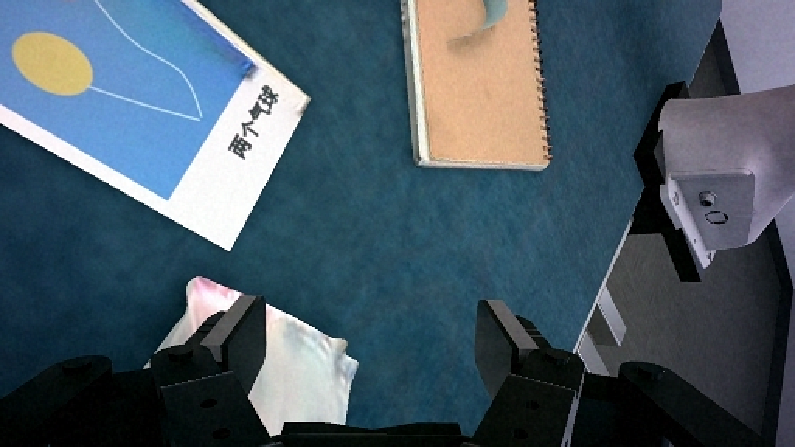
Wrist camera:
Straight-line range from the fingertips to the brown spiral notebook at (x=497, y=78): 27.8 centimeters.
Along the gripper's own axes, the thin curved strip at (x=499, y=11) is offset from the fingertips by 9.5 centimeters right, 14.6 centimeters up and 23.8 centimeters forward.
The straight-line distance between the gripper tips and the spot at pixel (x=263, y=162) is 12.5 centimeters.
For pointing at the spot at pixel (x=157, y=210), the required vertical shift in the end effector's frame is up.
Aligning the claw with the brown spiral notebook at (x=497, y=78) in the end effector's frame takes 9.7 centimeters right and 9.8 centimeters up.
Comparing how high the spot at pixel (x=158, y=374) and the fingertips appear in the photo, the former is lower.
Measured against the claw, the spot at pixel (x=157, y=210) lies left.
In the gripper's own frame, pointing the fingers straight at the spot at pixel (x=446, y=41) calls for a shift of 5.2 centimeters right and 12.0 centimeters up.
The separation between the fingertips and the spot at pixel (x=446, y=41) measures 24.7 centimeters.
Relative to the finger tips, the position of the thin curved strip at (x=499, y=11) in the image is higher.
